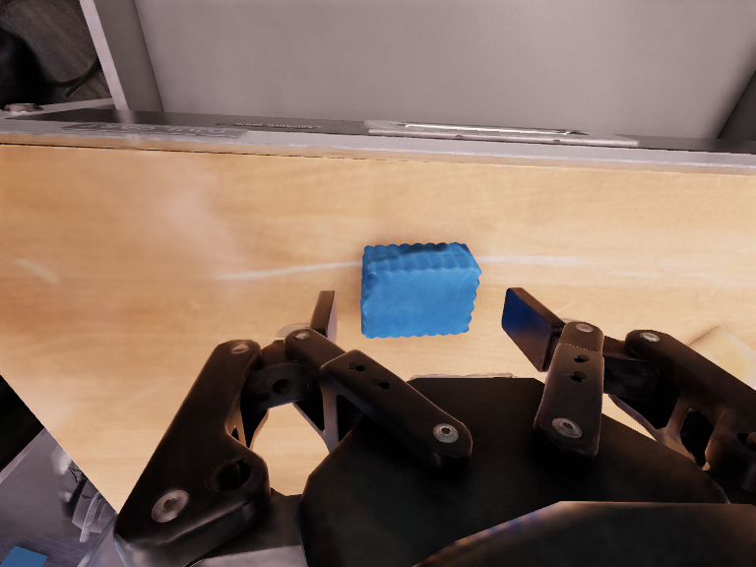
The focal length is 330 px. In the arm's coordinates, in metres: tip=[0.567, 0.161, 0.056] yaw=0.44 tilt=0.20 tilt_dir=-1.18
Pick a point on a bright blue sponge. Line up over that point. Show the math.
Bright blue sponge: pixel (433, 281)
Spot straight below the gripper: (414, 290)
Offset right in the image ≈ 0.009 m
Offset up in the image ≈ 0.006 m
Image right, in the arm's axes = (cos(yaw), sin(yaw)) = (cos(0.44), sin(0.44)) = (0.905, 0.426)
Image up, in the arm's axes = (-sin(yaw), cos(yaw)) = (-0.426, 0.905)
Move = offset right * image right + offset up * image up = 0.009 * (0.905, 0.426) + 0.006 * (-0.426, 0.905) = (0.006, 0.009) m
New position = tip + move = (0.567, 0.161) + (0.006, 0.009) = (0.573, 0.170) m
Length of the move = sqrt(0.006^2 + 0.009^2) = 0.011 m
Lined up before the move (within 0.02 m)? 0.011 < 0.02, so yes
